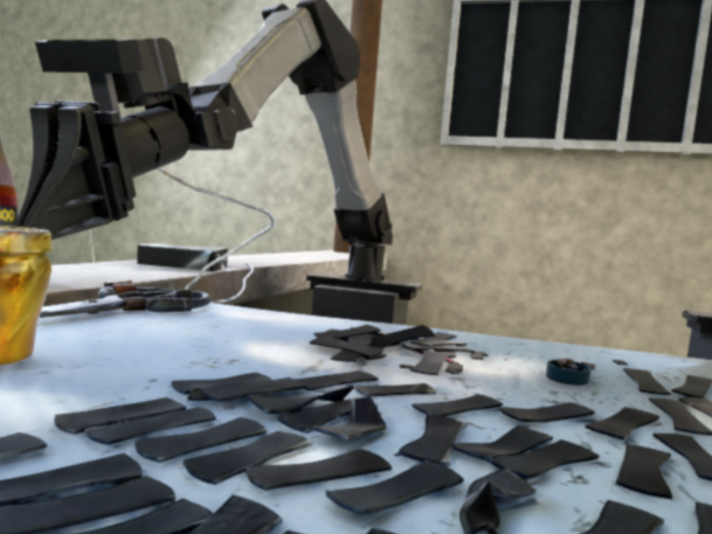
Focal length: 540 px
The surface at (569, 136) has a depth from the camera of 1.95 metres.
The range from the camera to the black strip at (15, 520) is 0.16 metres.
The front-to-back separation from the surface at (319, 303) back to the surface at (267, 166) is 1.34 metres.
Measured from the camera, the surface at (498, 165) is 2.02 metres away.
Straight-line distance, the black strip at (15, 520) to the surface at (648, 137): 2.11 metres.
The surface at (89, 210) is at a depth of 0.49 metres.
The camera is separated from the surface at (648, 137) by 1.88 metres.
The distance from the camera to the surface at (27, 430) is 0.24 metres.
